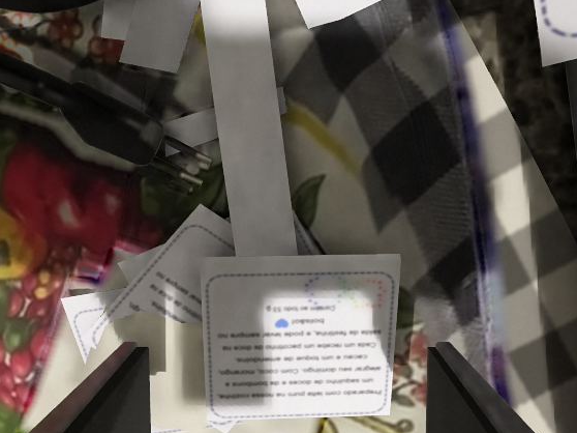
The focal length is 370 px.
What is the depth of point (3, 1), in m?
0.10
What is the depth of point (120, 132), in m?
0.11
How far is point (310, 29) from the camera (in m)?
0.11
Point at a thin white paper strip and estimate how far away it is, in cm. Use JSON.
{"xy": [250, 154], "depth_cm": 11.0}
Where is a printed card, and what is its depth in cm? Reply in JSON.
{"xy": [324, 355], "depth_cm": 11.8}
